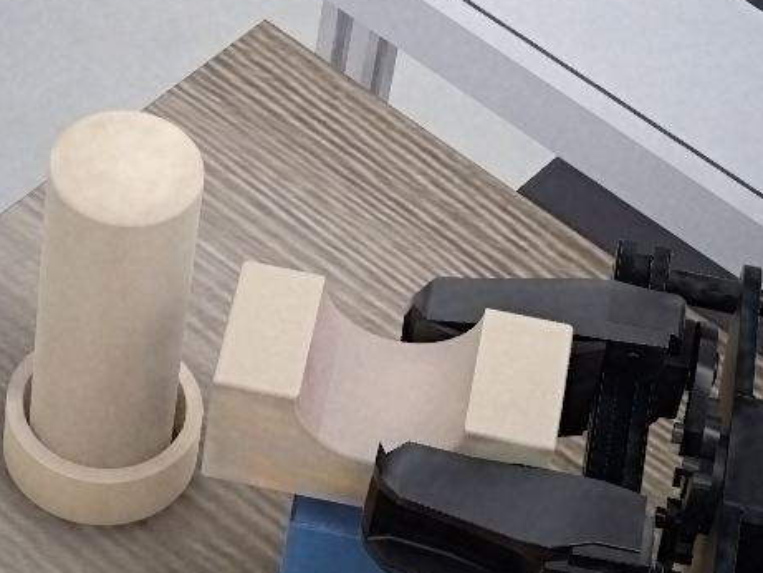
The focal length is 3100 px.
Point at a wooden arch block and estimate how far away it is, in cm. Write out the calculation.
Pixel: (282, 378)
Endpoints: (215, 366), (557, 434)
Size in the image = sqrt((557 - 215)^2 + (434 - 366)^2) = 349 px
True size: about 6.2 cm
Distance from the camera = focal length * true size / size in the image = 3100 * 6.2 / 349 = 55.1 cm
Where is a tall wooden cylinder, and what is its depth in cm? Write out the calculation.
Pixel: (149, 168)
Endpoints: (39, 282), (188, 296)
Size in the image = sqrt((188 - 39)^2 + (296 - 282)^2) = 150 px
True size: about 2.9 cm
Distance from the camera = focal length * true size / size in the image = 3100 * 2.9 / 150 = 59.9 cm
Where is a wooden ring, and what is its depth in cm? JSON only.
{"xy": [68, 489], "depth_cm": 62.9}
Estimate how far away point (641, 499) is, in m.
0.547
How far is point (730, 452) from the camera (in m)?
0.560
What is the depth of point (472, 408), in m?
0.551
